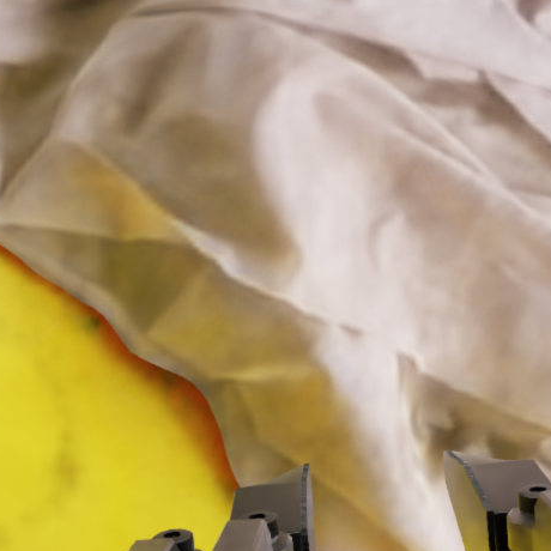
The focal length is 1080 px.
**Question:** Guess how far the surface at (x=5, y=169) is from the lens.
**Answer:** 25 cm

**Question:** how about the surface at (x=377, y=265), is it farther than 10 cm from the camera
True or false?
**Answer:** True

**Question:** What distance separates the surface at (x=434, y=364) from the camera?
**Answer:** 26 cm

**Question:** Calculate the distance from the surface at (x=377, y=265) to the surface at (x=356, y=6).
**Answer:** 6 cm

